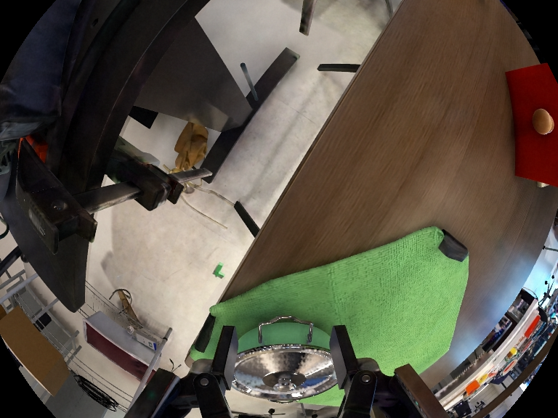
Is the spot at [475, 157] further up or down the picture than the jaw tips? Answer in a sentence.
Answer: The spot at [475, 157] is further up in the picture.
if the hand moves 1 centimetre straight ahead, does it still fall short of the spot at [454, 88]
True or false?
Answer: true
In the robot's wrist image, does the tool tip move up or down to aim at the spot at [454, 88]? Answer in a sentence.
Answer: To aim directly at the spot at [454, 88], the end effector must shift, in its own camera frame, up.
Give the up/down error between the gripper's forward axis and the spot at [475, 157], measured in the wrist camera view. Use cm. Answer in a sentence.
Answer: From the hand camera's perspective, the spot at [475, 157] is offset from the gripper centerline by 11.9 centimetres up.
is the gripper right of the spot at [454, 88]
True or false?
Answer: false
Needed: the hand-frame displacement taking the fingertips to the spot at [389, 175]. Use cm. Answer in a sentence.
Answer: Reaching the spot at [389, 175] means the fingers travel 6.9 centimetres to the right, 9.7 centimetres up and 2.9 centimetres forward.
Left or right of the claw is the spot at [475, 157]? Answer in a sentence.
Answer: In this image, the spot at [475, 157] sits on the gripper's right.
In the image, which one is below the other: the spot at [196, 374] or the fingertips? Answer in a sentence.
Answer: In the image, the spot at [196, 374] is below the fingertips.
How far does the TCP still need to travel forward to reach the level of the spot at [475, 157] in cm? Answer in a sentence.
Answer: To be level with the spot at [475, 157], the gripper must still advance 3.0 centimetres.
